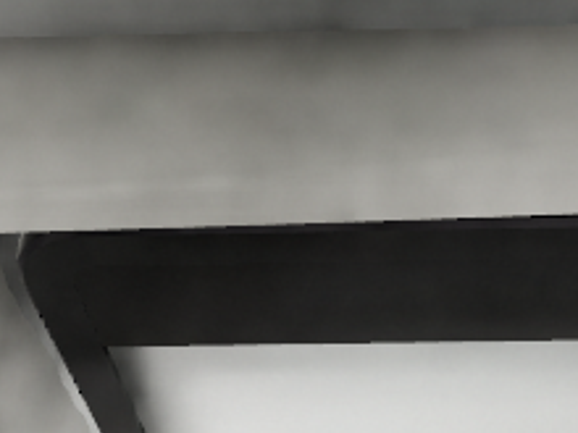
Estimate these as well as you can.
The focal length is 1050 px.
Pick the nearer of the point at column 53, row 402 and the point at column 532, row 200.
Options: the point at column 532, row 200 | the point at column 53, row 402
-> the point at column 532, row 200
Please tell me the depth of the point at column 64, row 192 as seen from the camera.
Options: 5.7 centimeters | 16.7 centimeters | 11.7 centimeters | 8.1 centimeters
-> 8.1 centimeters
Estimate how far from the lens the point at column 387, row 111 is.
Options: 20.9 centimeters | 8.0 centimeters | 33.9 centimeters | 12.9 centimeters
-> 8.0 centimeters
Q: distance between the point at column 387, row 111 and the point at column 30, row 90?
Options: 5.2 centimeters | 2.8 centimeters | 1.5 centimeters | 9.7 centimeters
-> 2.8 centimeters
